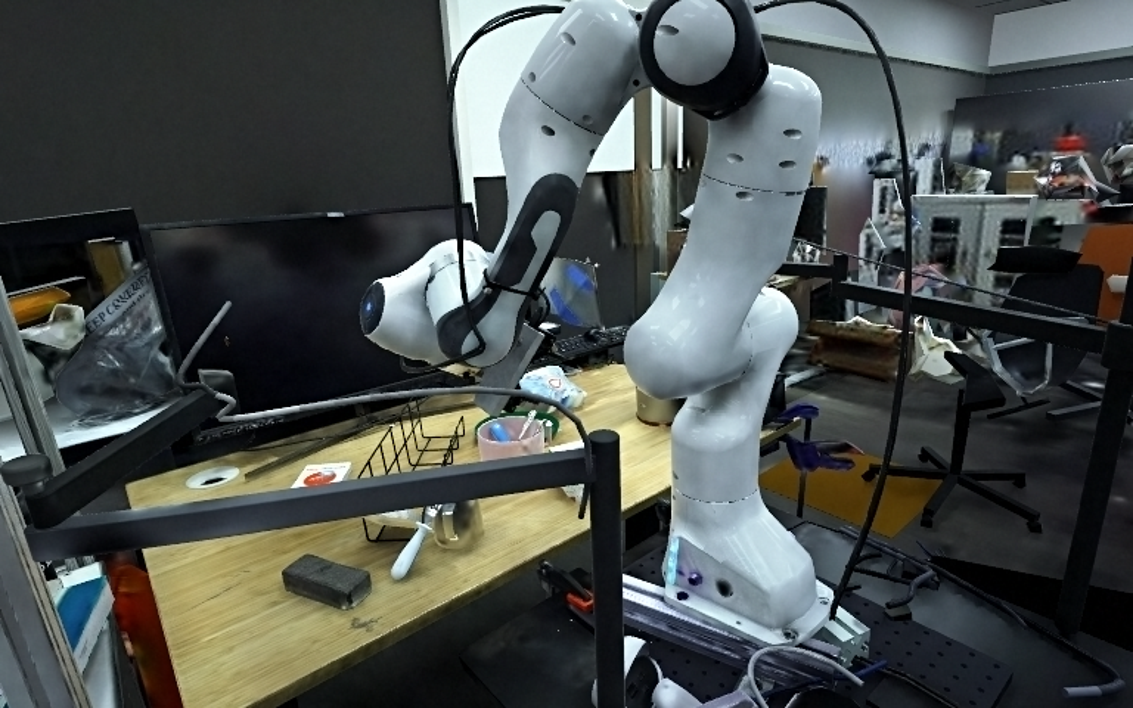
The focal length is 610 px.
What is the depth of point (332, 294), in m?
1.361
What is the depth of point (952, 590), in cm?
84.9
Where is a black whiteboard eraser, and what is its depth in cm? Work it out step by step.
Position in the image: (306, 583)
Opposite edges: (283, 569), (368, 594)
Size in the image = sqrt((368 - 283)^2 + (594 - 569)^2) = 89 px
Actual size ≈ 13.1 cm
Distance from the camera = focal length * actual size / size in the image = 610 * 13.1 / 89 = 89.8 cm
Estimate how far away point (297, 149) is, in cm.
244.2
